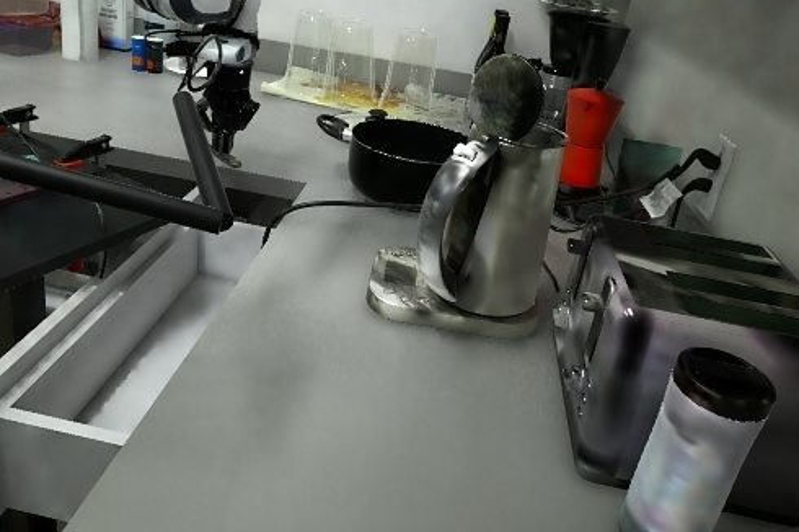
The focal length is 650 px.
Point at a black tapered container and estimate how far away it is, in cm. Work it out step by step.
Pixel: (592, 51)
Edges: (549, 47), (621, 58)
Apparent size = sqrt((621 - 549)**2 + (58 - 47)**2) = 73 px
Real size ~ 17.8 cm
Depth = focal length * real size / apparent size = 650 * 17.8 / 73 = 158.5 cm
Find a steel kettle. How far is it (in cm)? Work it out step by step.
Pixel: (511, 221)
Edges: (464, 312), (522, 57)
Apparent size = sqrt((522 - 464)**2 + (312 - 57)**2) = 262 px
Real size ~ 32.0 cm
Depth = focal length * real size / apparent size = 650 * 32.0 / 262 = 79.4 cm
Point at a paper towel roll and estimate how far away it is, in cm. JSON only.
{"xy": [77, 8], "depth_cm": 170.6}
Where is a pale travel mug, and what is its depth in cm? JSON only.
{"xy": [687, 475], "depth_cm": 50.1}
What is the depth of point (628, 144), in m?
1.104
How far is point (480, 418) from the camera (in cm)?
68.3
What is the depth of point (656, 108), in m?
1.352
